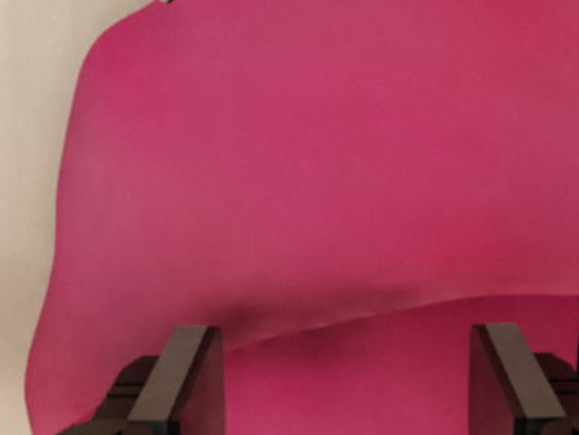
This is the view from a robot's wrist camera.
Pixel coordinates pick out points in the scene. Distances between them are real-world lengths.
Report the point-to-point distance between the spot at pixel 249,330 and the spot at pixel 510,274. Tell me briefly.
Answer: Roughly 4.6 cm in a straight line.
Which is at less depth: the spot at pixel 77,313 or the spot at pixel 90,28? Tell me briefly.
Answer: The spot at pixel 77,313.
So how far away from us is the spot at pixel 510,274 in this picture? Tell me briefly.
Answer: 16.6 cm, roughly.
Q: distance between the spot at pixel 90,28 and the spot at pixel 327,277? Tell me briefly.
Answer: Close to 7.4 cm.
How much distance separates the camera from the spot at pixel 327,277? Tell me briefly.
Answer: 16.5 cm or so.
